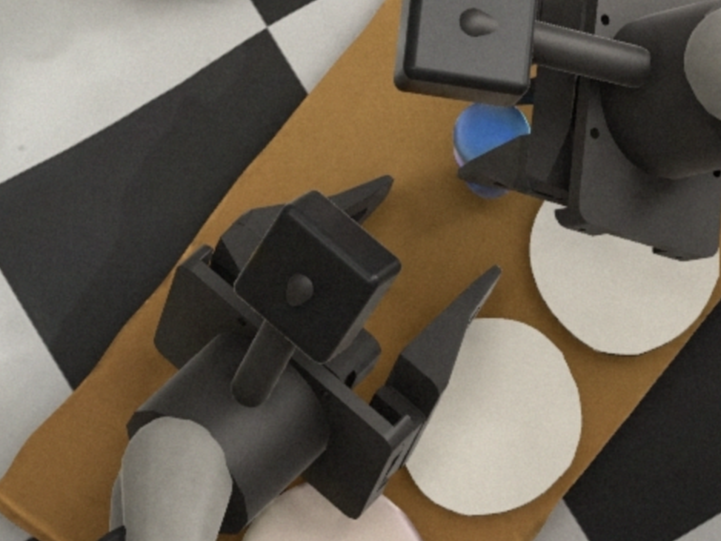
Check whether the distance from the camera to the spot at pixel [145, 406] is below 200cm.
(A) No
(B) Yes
B

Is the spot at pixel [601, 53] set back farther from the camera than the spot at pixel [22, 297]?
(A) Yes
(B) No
B

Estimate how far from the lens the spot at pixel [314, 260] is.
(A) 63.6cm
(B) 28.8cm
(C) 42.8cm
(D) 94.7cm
D

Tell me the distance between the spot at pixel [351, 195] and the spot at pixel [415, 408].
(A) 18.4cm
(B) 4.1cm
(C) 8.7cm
C

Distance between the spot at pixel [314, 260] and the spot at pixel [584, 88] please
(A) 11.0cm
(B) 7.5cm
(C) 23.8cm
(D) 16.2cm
A

